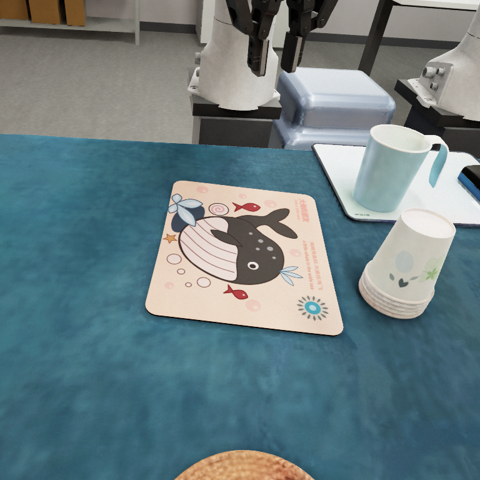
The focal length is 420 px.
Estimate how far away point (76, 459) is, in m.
0.31
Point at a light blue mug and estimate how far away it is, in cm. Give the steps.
Position in the image: (393, 144)
Endpoints: (389, 212), (413, 130)
Size in pixels = √((413 − 389)² + (212 − 130)²) = 85 px
Physical size ≈ 11.4 cm
Distance from the camera = focal length × physical size ÷ size in pixels = 420 × 11.4 ÷ 85 = 56.3 cm
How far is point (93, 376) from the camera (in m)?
0.37
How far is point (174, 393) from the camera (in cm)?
36.0
